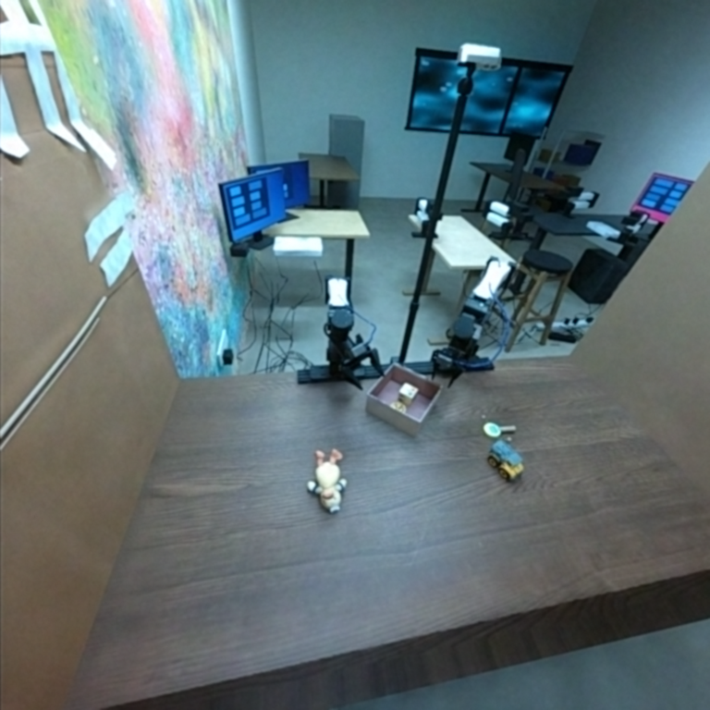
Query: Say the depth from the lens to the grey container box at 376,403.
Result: 100.7 centimetres.
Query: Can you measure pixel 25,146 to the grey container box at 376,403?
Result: 93.8 centimetres.
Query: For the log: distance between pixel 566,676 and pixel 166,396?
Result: 177.2 centimetres.
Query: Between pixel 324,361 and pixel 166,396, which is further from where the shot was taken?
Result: Pixel 324,361.
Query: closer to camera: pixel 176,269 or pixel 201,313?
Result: Pixel 176,269.
